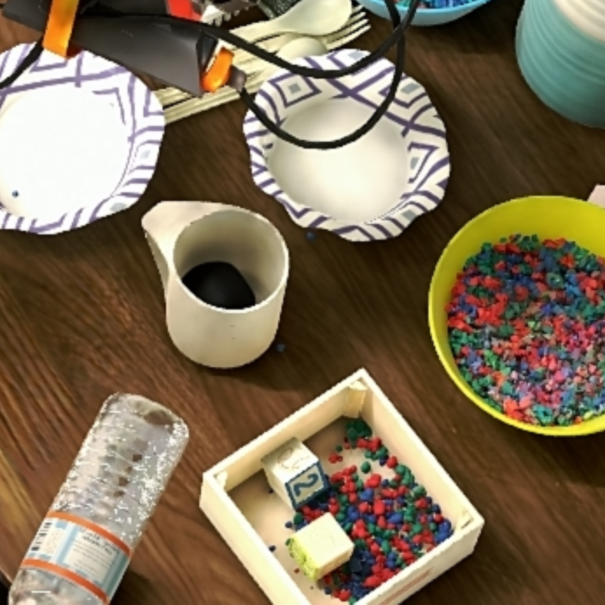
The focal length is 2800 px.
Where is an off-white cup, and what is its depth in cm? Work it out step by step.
Location: (236, 331)
Edge pixels: (215, 202), (215, 366)
Size in the image = 366 - 202 = 164 px
Physical size ≈ 11.8 cm
Depth = focal length × physical size / size in the image = 2800 × 11.8 / 164 = 201.5 cm
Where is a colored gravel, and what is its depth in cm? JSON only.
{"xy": [527, 326], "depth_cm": 193.8}
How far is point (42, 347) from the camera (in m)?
1.933
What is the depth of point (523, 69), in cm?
203.7
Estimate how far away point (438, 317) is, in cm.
189.7
